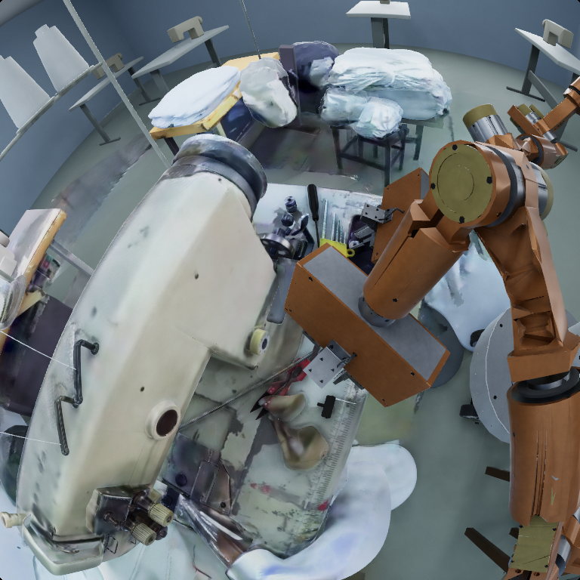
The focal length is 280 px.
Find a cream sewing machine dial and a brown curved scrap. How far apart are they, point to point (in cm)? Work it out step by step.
Cream sewing machine dial: at (260, 337), depth ≈ 37.4 cm
Brown curved scrap: at (308, 447), depth ≈ 34.1 cm
Difference across the image ≈ 16.4 cm
Depth difference = 37.4 − 34.1 = 3.3 cm
Straight-line distance = √(difference across the image² + depth difference²) = √(16.4² + 3.3²) = 16.7 cm
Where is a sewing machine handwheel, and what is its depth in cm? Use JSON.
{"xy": [234, 159], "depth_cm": 28.8}
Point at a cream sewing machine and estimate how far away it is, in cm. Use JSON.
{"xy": [155, 310], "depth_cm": 21.8}
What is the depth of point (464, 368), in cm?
103.6
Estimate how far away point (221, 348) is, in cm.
33.0
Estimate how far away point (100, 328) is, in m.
0.202
